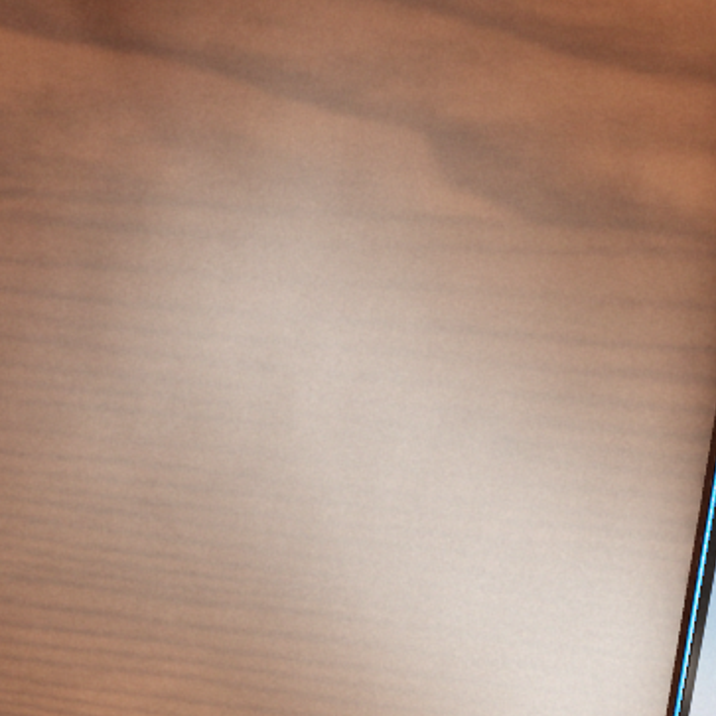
Camera distance of the spot at pixel (42, 237), in cm? Just the number. Answer: 15.6
Checking: how far is the spot at pixel (95, 257) from my camera right now, in cm? Just the number. Answer: 15.6
Compute the depth of the spot at pixel (318, 458) in camera coordinates. Use cm. Just the number. Answer: 16.6
Estimate depth: the spot at pixel (44, 158). Use cm. Just the number. Answer: 15.1
Report the point-to-point distance between the spot at pixel (429, 436) and the spot at pixel (44, 158). Use cm. Just the number. Answer: 6.9
